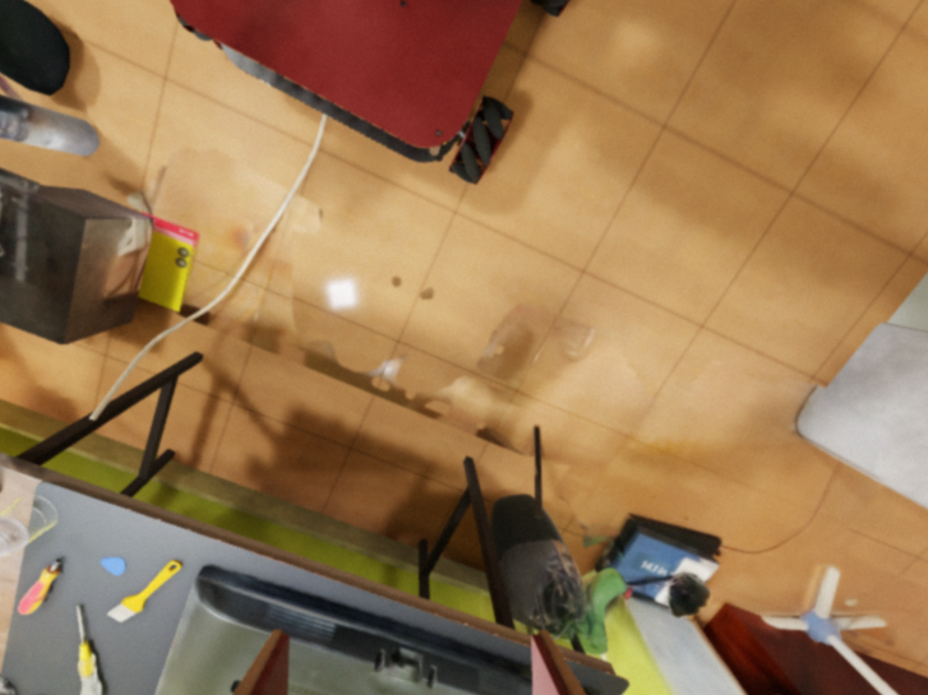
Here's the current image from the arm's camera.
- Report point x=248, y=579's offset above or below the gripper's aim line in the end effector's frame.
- down 14.5 cm
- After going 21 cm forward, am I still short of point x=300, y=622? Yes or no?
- yes
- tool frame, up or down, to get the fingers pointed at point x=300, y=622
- down
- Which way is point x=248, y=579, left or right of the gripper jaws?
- left
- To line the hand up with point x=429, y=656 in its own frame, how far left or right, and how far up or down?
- right 2.2 cm; down 24.7 cm
